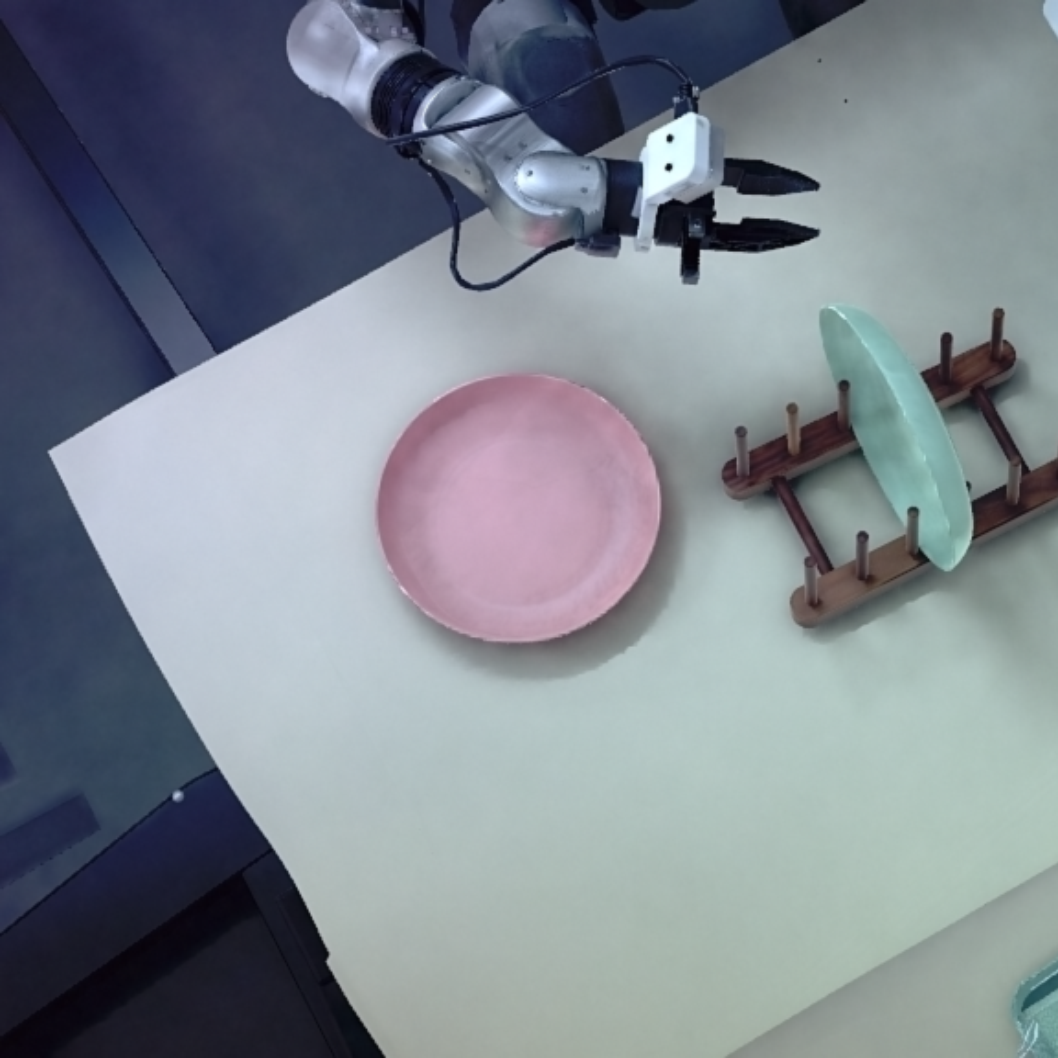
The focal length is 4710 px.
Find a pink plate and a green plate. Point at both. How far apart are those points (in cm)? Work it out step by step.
Pink plate: at (520, 487), depth ≈ 316.1 cm
Green plate: at (921, 436), depth ≈ 296.3 cm
Offset in the image plane ≈ 26.2 cm
Depth offset = 316.1 - 296.3 = 19.8 cm
Total distance = √(offset in the image plane² + depth offset²) = √(26.2² + 19.8²) = 32.8 cm
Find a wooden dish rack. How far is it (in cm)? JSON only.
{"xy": [855, 579], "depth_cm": 311.8}
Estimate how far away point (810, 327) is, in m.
3.197
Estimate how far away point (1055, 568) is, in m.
3.135
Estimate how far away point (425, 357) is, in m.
3.200
